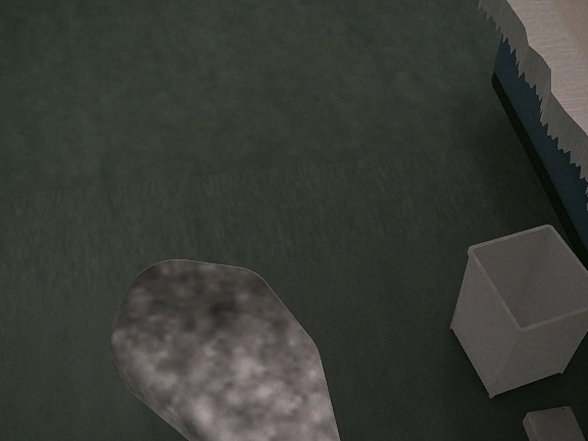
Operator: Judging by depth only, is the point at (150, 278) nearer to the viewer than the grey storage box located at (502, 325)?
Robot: Yes
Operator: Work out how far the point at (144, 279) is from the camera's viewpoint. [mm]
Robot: 917 millimeters
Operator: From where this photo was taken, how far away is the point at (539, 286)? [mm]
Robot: 1427 millimeters
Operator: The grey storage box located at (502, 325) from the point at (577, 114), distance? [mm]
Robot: 638 millimeters
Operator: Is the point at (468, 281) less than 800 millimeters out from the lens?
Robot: No
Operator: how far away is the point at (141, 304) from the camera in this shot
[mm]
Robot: 897 millimeters
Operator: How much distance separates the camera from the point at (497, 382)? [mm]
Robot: 1353 millimeters
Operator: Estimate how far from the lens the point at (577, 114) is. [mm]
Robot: 698 millimeters
